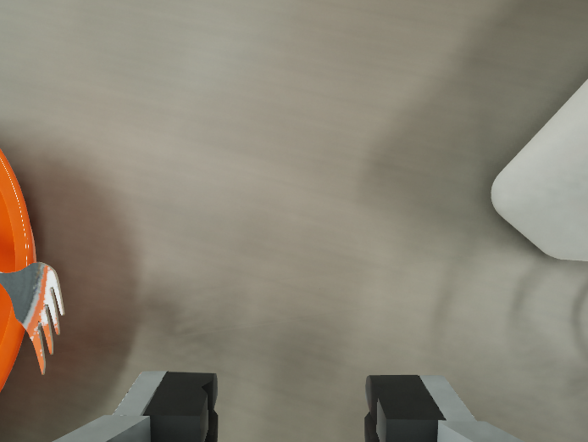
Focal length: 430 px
<question>How much space is there between your fingertips and the silver utensil @ (30, 302) (centimeters)? Tell me briefly.</question>
<answer>From the fingertips, the distance to the silver utensil @ (30, 302) comes to 11.5 cm.</answer>
<question>How much space is there between your fingertips and the surface at (241, 187) (centimeters)? Tell me briefly.</question>
<answer>From the fingertips, the distance to the surface at (241, 187) comes to 13.7 cm.</answer>
<question>How much space is there between your fingertips and the surface at (343, 187) (centimeters)? Tell me briefly.</question>
<answer>From the fingertips, the distance to the surface at (343, 187) comes to 13.3 cm.</answer>
<question>How much space is there between your fingertips and the surface at (555, 428) (centimeters)? Tell me briefly.</question>
<answer>From the fingertips, the distance to the surface at (555, 428) comes to 16.3 cm.</answer>
